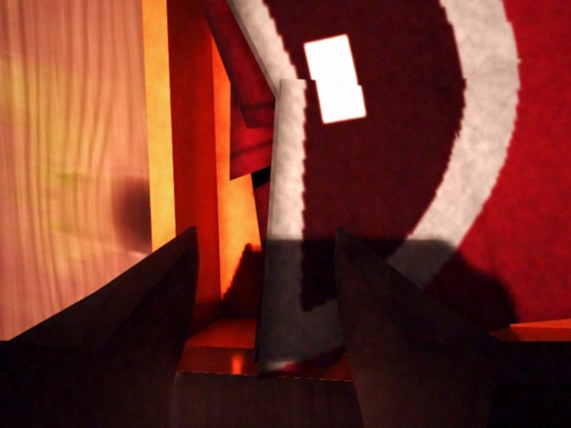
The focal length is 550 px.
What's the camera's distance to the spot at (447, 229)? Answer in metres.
0.152 m

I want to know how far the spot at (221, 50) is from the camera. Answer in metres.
0.157 m

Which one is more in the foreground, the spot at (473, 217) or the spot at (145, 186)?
the spot at (473, 217)

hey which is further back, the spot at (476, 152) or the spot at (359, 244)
the spot at (476, 152)

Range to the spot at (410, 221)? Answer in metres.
0.151 m

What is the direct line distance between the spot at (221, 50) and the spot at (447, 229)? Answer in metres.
0.082 m

